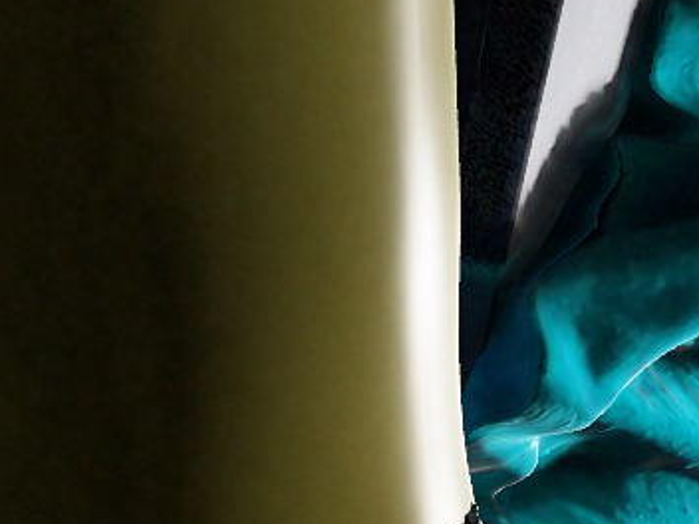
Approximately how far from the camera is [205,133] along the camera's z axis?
6.1cm

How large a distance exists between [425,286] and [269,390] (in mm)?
12

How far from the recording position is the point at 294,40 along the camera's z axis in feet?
0.201

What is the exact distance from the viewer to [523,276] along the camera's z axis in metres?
0.192

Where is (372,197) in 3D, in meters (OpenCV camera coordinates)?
(0.001, -0.003, 0.067)

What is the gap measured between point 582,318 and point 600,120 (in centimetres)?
3.2

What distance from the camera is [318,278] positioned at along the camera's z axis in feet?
0.218

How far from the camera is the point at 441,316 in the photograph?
0.249 feet

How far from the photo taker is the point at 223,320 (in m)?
0.065

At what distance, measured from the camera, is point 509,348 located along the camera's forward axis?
0.621 ft

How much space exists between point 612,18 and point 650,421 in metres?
0.071

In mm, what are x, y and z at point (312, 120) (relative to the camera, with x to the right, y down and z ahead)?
(-2, -7, 63)

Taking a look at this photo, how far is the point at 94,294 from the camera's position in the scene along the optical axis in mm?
62

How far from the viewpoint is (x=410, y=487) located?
7.7 centimetres

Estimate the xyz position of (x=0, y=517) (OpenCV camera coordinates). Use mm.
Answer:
(-19, 14, 67)

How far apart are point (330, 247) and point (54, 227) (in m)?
0.015
